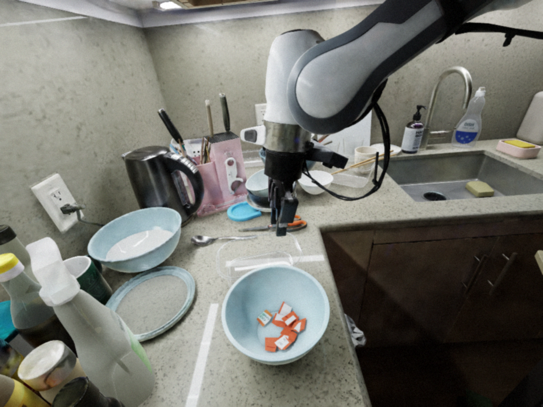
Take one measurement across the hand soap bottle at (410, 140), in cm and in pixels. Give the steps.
Physical size ≈ 14.8 cm
Edge pixels: (408, 153), (416, 120)
Size in the image = √((416 − 408)² + (153 − 120)²) = 34 px
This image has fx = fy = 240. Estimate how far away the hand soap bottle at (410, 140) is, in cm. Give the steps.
Depth = focal length × physical size ÷ size in the image = 240 × 14.8 ÷ 34 = 104.5 cm
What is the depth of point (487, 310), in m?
0.992
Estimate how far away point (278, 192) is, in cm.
46.8
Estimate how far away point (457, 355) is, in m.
1.166
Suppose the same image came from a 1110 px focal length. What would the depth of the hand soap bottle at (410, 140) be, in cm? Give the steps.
Depth = focal length × physical size ÷ size in the image = 1110 × 14.8 ÷ 34 = 483.2 cm
